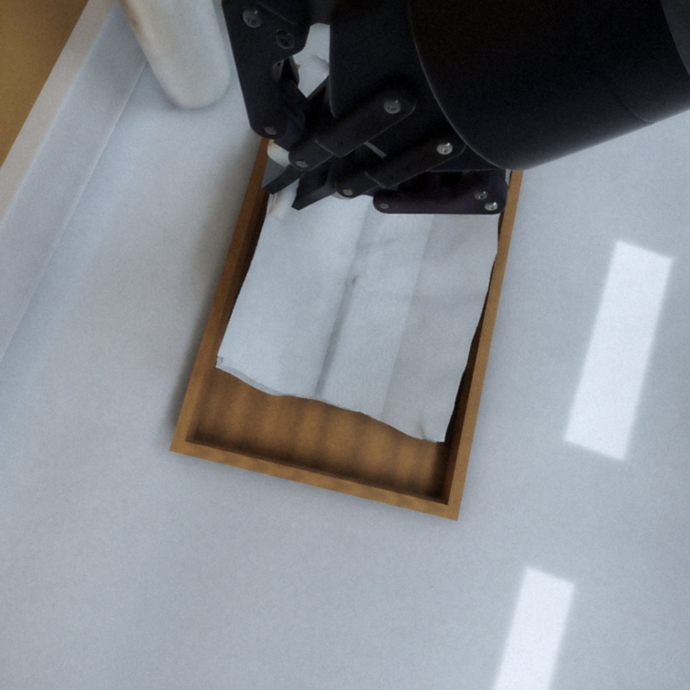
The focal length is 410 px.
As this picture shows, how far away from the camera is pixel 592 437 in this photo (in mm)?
300

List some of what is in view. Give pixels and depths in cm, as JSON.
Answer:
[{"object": "wooden tray", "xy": [227, 459], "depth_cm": 26.5}, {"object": "white paper roll", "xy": [184, 48], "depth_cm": 27.4}]

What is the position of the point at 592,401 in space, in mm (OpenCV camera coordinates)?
(182, 41, 304)

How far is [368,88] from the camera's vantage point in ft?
0.419

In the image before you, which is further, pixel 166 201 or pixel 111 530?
pixel 166 201

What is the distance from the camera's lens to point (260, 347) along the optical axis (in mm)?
228

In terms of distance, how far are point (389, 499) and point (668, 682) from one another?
0.229 metres

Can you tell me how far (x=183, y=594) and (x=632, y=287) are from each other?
1.287ft

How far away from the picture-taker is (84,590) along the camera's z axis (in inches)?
10.79

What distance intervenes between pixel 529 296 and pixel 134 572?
341 millimetres

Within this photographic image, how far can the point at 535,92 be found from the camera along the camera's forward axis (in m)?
0.090

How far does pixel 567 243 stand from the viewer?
1.054 ft

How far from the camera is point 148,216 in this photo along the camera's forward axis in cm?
31.3

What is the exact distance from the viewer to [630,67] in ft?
0.260

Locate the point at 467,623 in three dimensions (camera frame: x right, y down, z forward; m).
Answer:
(0.083, 0.188, 0.279)

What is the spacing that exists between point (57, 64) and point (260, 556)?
35.7 cm

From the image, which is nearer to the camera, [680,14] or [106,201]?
[680,14]

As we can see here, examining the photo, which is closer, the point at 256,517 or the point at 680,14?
the point at 680,14
